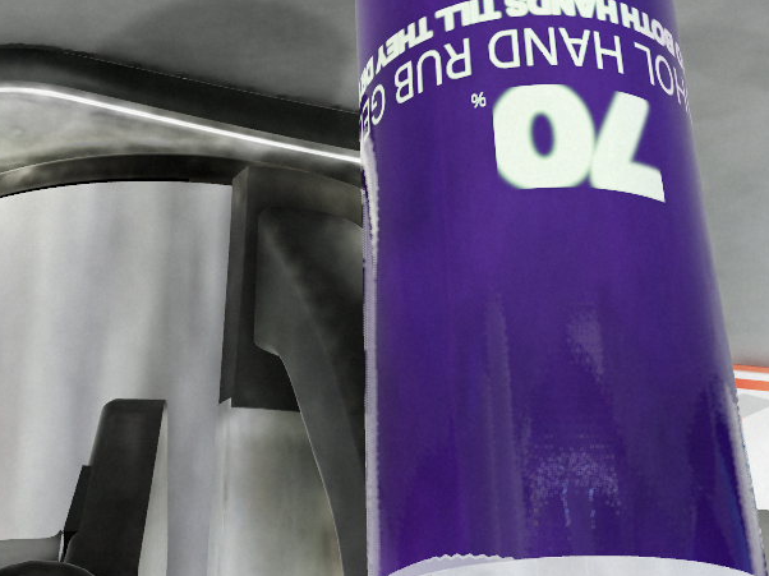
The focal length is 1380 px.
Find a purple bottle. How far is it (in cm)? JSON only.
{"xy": [546, 220], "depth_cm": 16.5}
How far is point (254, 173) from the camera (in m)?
0.294
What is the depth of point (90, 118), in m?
0.294
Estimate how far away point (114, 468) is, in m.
0.132
